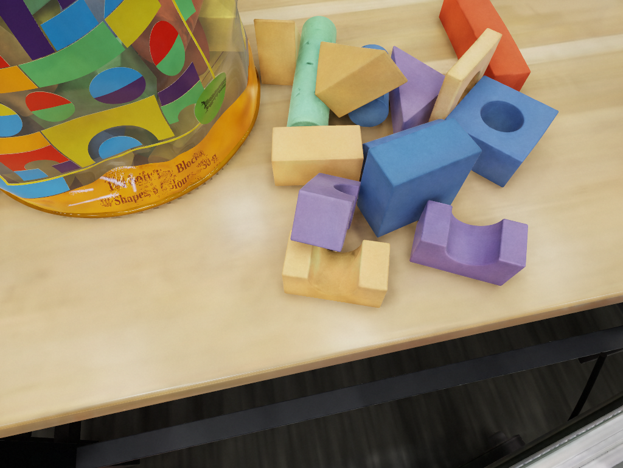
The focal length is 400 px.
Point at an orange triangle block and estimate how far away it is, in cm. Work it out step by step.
Location: (356, 75)
Opposite edges: (316, 77), (395, 88)
Apparent span = √((395 − 316)² + (88 − 77)²) = 80 px
Actual span ≈ 7.4 cm
Distance from the camera = focal length × actual span ÷ apparent span = 400 × 7.4 ÷ 80 = 37.0 cm
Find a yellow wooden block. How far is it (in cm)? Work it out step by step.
Location: (318, 266)
Opposite edges: (284, 261), (388, 276)
Apparent span = √((388 − 284)² + (276 − 261)²) = 105 px
Actual span ≈ 7.4 cm
Distance from the camera = focal length × actual span ÷ apparent span = 400 × 7.4 ÷ 105 = 28.2 cm
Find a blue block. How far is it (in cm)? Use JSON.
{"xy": [432, 159], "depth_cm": 28.4}
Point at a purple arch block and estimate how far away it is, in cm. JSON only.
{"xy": [443, 236], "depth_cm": 29.6}
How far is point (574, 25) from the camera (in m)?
0.480
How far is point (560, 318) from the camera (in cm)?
138.7
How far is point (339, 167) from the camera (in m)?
0.344
